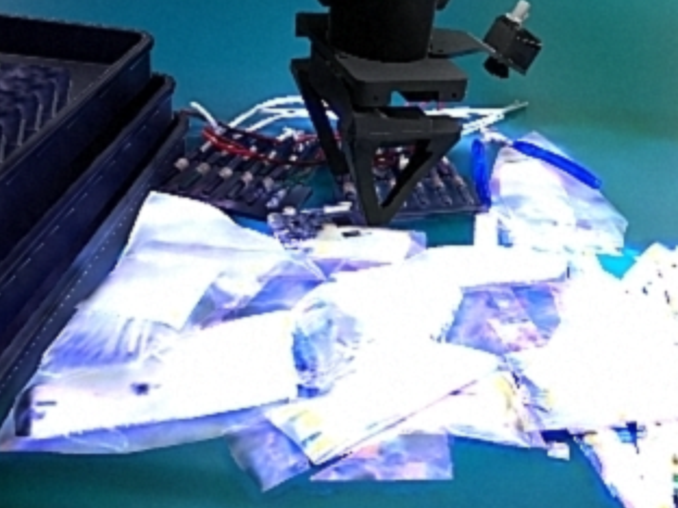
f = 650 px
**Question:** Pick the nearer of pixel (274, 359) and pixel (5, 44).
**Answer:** Pixel (274, 359) is nearer the lens.

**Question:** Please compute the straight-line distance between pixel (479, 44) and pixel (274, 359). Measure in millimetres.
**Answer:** approx 211 millimeters

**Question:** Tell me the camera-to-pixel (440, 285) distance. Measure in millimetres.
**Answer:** That's 373 millimeters.

